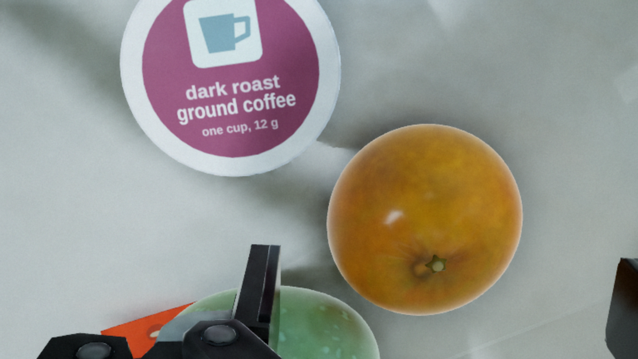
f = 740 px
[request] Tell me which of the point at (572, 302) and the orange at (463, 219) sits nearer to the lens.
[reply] orange at (463, 219)
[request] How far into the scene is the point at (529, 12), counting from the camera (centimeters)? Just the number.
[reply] 20.8
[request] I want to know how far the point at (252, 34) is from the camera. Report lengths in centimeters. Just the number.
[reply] 16.5
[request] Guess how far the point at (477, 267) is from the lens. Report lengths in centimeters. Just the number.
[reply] 18.5
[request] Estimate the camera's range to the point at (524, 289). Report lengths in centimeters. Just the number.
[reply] 23.3
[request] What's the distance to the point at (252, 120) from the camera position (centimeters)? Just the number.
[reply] 17.1
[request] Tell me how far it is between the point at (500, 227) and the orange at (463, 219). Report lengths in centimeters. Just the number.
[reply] 1.1
